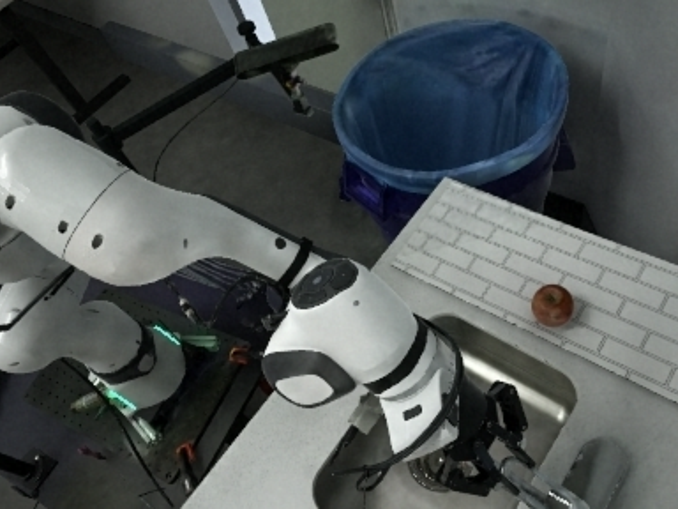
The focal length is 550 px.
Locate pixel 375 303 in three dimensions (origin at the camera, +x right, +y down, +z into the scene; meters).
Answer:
(0.033, 0.045, 0.507)

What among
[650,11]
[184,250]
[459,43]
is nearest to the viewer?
[184,250]

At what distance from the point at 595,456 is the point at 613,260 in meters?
0.329

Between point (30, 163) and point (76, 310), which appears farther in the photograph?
point (76, 310)

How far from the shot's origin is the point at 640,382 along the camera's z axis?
0.794 meters

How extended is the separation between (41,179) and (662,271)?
2.877 ft

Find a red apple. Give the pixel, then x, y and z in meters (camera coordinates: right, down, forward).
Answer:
(555,303), at (0.332, 0.075, 0.843)

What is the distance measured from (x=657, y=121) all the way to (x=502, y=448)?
763 mm

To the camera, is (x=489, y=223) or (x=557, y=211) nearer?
(x=489, y=223)

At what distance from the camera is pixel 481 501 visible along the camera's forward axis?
35.73 inches

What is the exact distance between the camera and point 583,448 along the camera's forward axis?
763 mm

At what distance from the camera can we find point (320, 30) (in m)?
0.863

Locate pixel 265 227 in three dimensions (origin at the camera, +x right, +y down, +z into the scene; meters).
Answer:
(-0.082, -0.031, 0.626)

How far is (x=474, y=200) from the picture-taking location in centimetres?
105.7

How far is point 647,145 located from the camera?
1.240 meters

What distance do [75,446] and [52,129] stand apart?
0.840m

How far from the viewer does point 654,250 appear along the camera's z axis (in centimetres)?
132.7

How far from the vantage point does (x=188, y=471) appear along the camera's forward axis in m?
1.010

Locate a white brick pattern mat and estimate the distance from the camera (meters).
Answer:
(661, 331), 0.826 meters

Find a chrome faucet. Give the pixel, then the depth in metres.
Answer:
(558, 495), 0.655 metres
